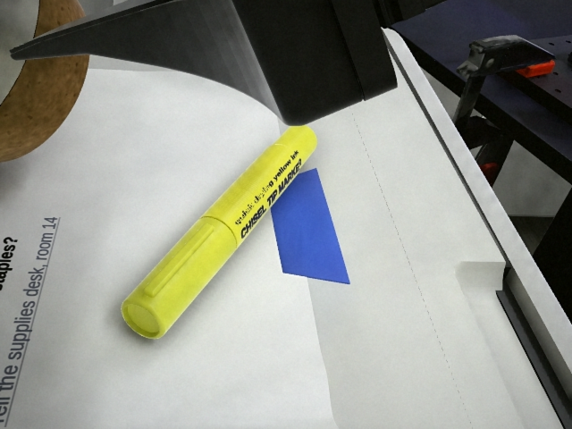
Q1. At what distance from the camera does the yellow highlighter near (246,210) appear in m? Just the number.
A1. 0.206

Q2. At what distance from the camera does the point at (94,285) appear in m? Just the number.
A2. 0.191

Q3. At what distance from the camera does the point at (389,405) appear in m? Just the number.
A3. 0.174

